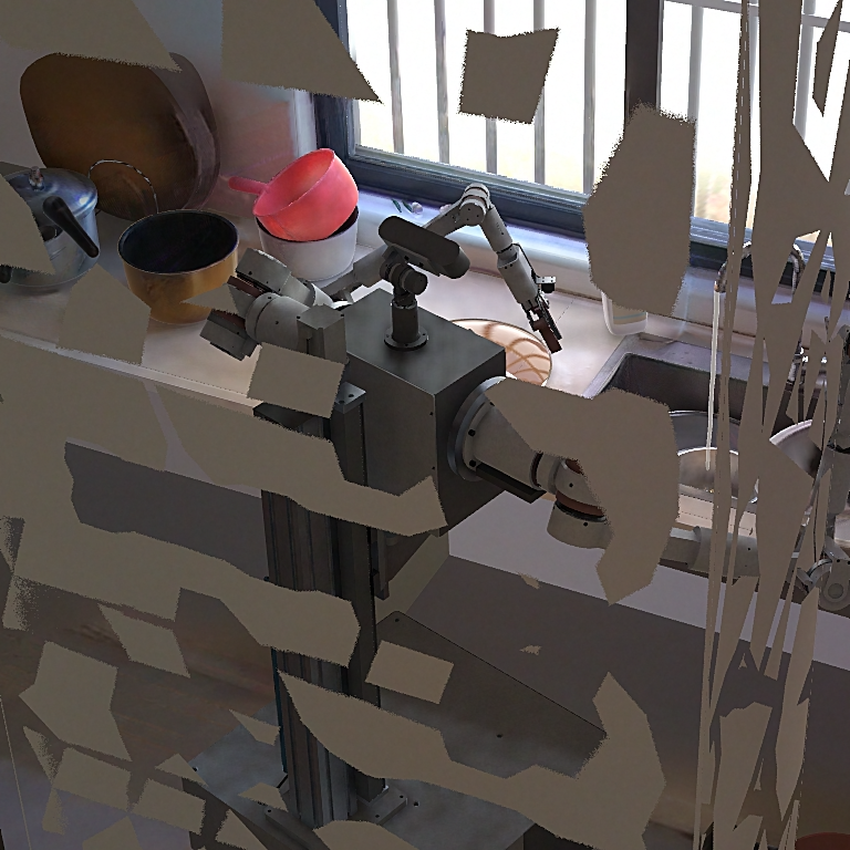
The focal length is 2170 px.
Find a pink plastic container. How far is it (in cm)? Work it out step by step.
Position in the image: (281, 203)
Opposite edges: (254, 214), (355, 183)
Size in pixels = √((355 - 254)² + (214 - 183)²) = 106 px
Actual size ≈ 21.6 cm
Distance from the camera = focal length × actual size / size in pixels = 2170 × 21.6 / 106 = 442.2 cm
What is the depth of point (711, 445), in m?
4.14
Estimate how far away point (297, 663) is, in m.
3.45
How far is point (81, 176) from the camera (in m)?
4.44
